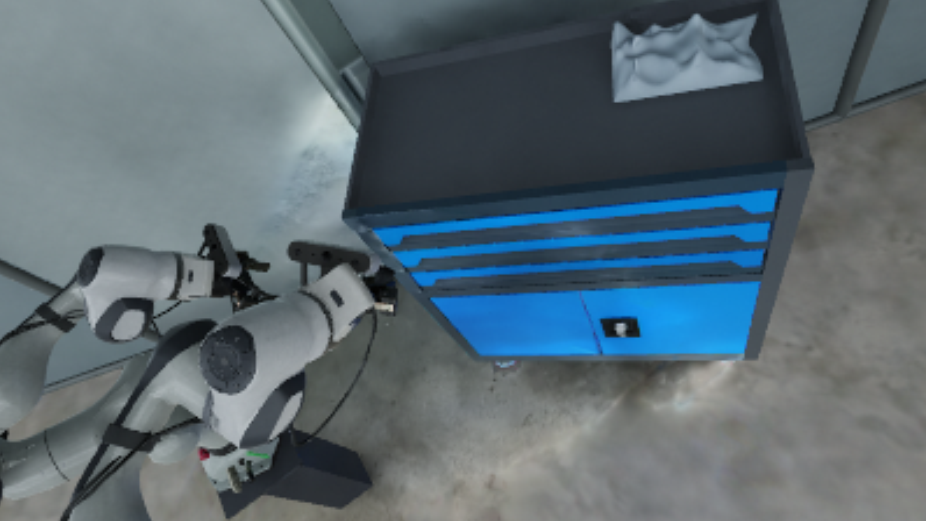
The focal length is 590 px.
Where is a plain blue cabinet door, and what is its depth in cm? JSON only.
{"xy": [485, 319], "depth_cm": 153.9}
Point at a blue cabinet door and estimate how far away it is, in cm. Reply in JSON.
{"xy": [696, 308], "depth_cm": 133.6}
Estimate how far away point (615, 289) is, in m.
1.296
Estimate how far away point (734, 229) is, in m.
1.032
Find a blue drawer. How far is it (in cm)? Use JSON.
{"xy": [634, 245], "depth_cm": 113.2}
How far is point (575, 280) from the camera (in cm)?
127.8
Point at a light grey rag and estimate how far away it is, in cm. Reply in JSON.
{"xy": [722, 56], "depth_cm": 102.2}
